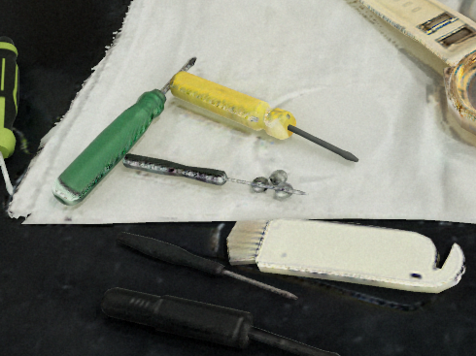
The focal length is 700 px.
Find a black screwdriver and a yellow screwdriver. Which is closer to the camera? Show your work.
Black screwdriver: pixel (208, 324), depth ≈ 22.3 cm
Yellow screwdriver: pixel (260, 114), depth ≈ 27.9 cm
Comparison: 22.3 < 27.9
Closer to the camera: black screwdriver
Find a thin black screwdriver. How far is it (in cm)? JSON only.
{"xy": [179, 253], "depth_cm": 25.1}
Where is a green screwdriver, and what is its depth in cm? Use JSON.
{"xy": [67, 191], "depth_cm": 27.0}
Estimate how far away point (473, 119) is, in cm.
25.2
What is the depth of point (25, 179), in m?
0.297
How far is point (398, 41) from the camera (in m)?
0.307
